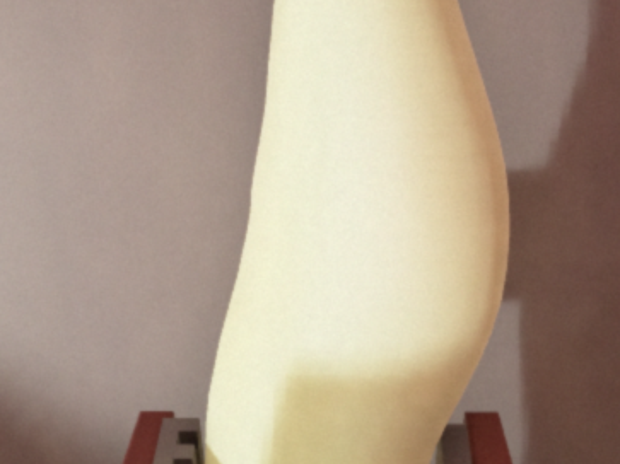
Question: distance from point x=255, y=362 to the curved cream strip seen at x=366, y=110? Give it in cm. Use a full sentence.
Answer: The vector from point x=255, y=362 to the curved cream strip seen at x=366, y=110 has a length of 2.7 cm.

Question: What is the distance between the camera and the curved cream strip seen at x=366, y=110? Give it in cm. Use a full sentence.
Answer: The curved cream strip seen at x=366, y=110 has a depth from the camera of 8.5 cm.

Question: Does the gap between the lens and point x=357, y=243 exceed 7 cm? Write 1 for yes and 0 for no.
Answer: 1

